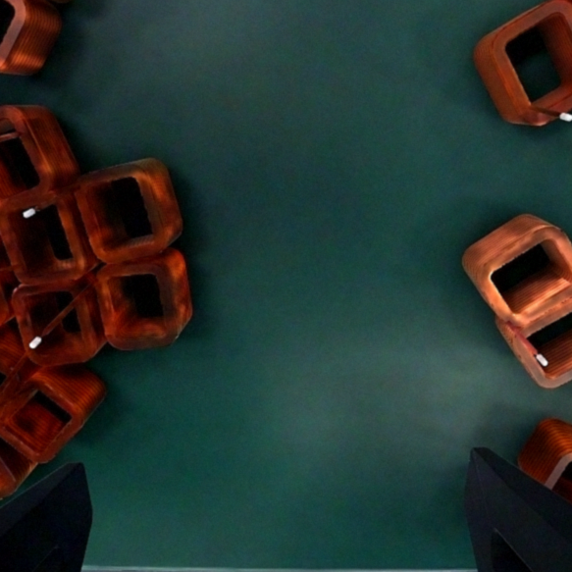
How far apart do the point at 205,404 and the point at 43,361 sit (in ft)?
0.20

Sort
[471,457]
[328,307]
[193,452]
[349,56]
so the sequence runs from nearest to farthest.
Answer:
[471,457] → [349,56] → [328,307] → [193,452]

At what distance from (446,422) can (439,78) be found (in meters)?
0.12

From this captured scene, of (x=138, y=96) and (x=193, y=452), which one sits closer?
(x=138, y=96)

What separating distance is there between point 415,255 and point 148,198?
9.3cm

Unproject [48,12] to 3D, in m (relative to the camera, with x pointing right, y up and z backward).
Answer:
(-0.074, 0.085, -0.184)

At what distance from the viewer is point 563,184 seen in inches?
7.73

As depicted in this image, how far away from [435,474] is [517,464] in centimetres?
3.2

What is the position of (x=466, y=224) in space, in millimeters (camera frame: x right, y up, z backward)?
(62, 21, -202)

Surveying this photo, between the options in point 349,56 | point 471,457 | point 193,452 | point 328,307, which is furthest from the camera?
point 193,452

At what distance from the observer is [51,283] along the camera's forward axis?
7.67 inches

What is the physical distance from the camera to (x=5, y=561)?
0.08 metres

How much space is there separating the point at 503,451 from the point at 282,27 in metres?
0.17

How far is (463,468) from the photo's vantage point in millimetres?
230

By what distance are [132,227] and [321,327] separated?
0.252 ft

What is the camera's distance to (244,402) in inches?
8.98

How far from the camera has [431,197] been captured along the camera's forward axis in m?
0.20

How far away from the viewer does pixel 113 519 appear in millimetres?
248

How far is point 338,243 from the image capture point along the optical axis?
0.681ft

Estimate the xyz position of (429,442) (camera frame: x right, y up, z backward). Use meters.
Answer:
(0.055, -0.060, -0.228)

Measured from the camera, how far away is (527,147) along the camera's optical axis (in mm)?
194

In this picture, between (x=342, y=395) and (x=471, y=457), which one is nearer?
(x=471, y=457)

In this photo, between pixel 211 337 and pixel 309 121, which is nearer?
pixel 309 121
